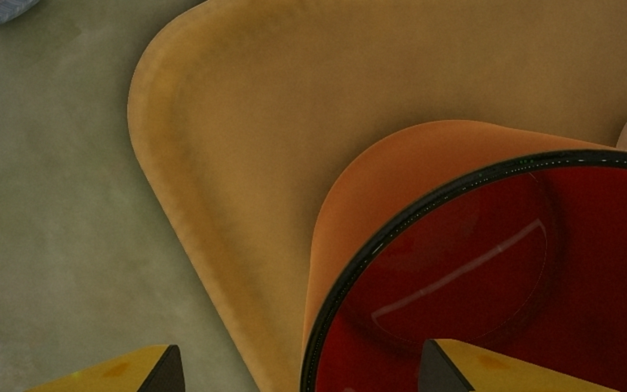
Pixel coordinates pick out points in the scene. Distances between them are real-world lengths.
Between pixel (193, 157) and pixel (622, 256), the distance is 126 mm.
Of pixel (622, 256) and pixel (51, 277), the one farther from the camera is pixel (51, 277).
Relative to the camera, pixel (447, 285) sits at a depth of 165 mm.
